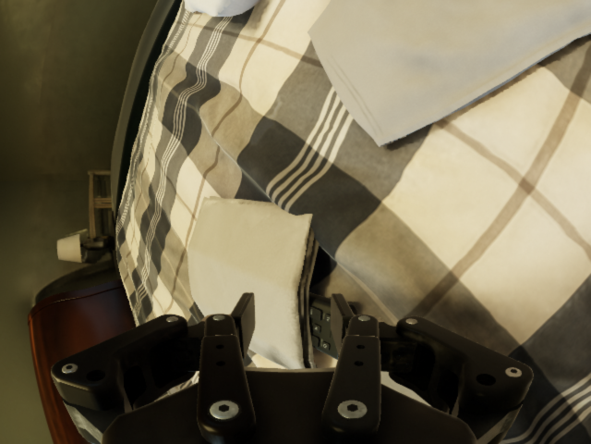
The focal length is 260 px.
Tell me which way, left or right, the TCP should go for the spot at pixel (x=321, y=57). right
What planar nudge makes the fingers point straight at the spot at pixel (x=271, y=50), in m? left: 0.026m, up: 0.244m
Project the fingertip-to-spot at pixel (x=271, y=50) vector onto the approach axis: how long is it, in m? roughly 0.126m
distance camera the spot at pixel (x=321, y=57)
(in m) roughly 0.188m
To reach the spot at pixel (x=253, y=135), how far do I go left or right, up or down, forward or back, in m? left: 0.046m, up: 0.140m, forward: 0.142m
